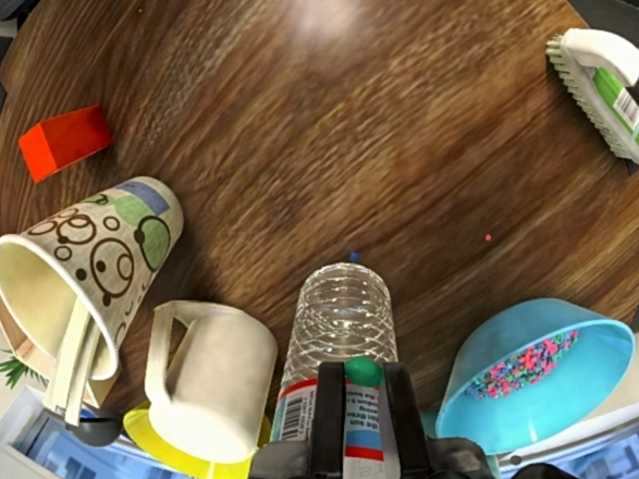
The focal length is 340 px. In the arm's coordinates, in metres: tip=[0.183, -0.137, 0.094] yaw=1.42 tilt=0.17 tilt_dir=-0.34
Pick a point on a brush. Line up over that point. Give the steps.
Brush: at (602, 75)
Spot straight below the gripper: (358, 202)
Offset right in the picture ≈ 0.137 m
Offset up in the picture ≈ 0.095 m
Picture right, in the arm's axes = (cos(yaw), sin(yaw)) = (cos(1.42), sin(1.42)) = (0.150, 0.989)
Picture up, in the arm's axes = (-sin(yaw), cos(yaw)) = (-0.989, 0.150)
Move = offset right × picture right + offset up × picture up = 0.137 × (0.150, 0.989) + 0.095 × (-0.989, 0.150) = (-0.073, 0.150) m
New position = tip + move = (0.183, -0.137) + (-0.073, 0.150) = (0.110, 0.013) m
Distance to move = √((-0.073)² + 0.150²) = 0.167 m
Lined up before moving (within 0.02 m)? 0.167 ≥ 0.02, so no
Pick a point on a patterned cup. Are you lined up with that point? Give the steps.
Patterned cup: at (101, 229)
Spot straight below the gripper: (358, 202)
Offset right in the picture ≈ -0.124 m
Offset up in the picture ≈ 0.018 m (as if seen from straight overhead; perspective puts the point's pixel below the landing spot)
Picture right, in the arm's axes = (cos(yaw), sin(yaw)) = (cos(1.42), sin(1.42)) = (0.150, 0.989)
Picture up, in the arm's axes = (-sin(yaw), cos(yaw)) = (-0.989, 0.150)
Move = offset right × picture right + offset up × picture up = -0.124 × (0.150, 0.989) + 0.018 × (-0.989, 0.150) = (-0.036, -0.120) m
New position = tip + move = (0.183, -0.137) + (-0.036, -0.120) = (0.147, -0.257) m
Distance to move = √((-0.036)² + (-0.120)²) = 0.125 m
Lined up (within 0.02 m)? 0.125 ≥ 0.02, so no
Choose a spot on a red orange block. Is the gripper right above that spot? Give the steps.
Red orange block: at (88, 124)
Spot straight below the gripper: (358, 202)
Offset right in the picture ≈ -0.171 m
Offset up in the picture ≈ 0.062 m
Picture right, in the arm's axes = (cos(yaw), sin(yaw)) = (cos(1.42), sin(1.42)) = (0.150, 0.989)
Picture up, in the arm's axes = (-sin(yaw), cos(yaw)) = (-0.989, 0.150)
Move = offset right × picture right + offset up × picture up = -0.171 × (0.150, 0.989) + 0.062 × (-0.989, 0.150) = (-0.087, -0.160) m
New position = tip + move = (0.183, -0.137) + (-0.087, -0.160) = (0.096, -0.297) m
Distance to move = √((-0.087)² + (-0.160)²) = 0.182 m
Lined up (within 0.02 m)? 0.182 ≥ 0.02, so no
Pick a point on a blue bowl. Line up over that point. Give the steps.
Blue bowl: at (577, 379)
Spot straight below the gripper: (358, 202)
Offset right in the picture ≈ 0.215 m
Offset up in the picture ≈ -0.159 m
Picture right, in the arm's axes = (cos(yaw), sin(yaw)) = (cos(1.42), sin(1.42)) = (0.150, 0.989)
Picture up, in the arm's axes = (-sin(yaw), cos(yaw)) = (-0.989, 0.150)
Move = offset right × picture right + offset up × picture up = 0.215 × (0.150, 0.989) + (-0.159) × (-0.989, 0.150) = (0.190, 0.189) m
New position = tip + move = (0.183, -0.137) + (0.190, 0.189) = (0.373, 0.052) m
Distance to move = √(0.190² + 0.189²) = 0.268 m
Lined up before moving (within 0.02 m)? 0.268 ≥ 0.02, so no
